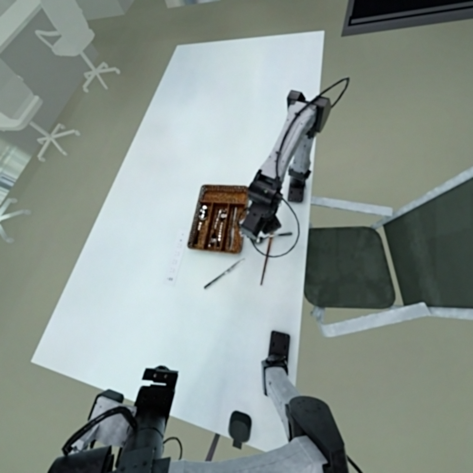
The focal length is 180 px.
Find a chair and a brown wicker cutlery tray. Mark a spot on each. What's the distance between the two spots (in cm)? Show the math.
Chair: at (431, 225), depth: about 71.8 cm
Brown wicker cutlery tray: at (210, 199), depth: about 90.9 cm
Offset across the image: about 92.2 cm
Depth offset = 90.9 - 71.8 = 19.1 cm
Total distance = sqrt(offset across the image^2 + depth offset^2) = sqrt(92.2^2 + 19.1^2) = 94.2 cm
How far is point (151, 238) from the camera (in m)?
0.894
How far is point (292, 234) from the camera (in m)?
0.784
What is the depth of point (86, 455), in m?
0.229
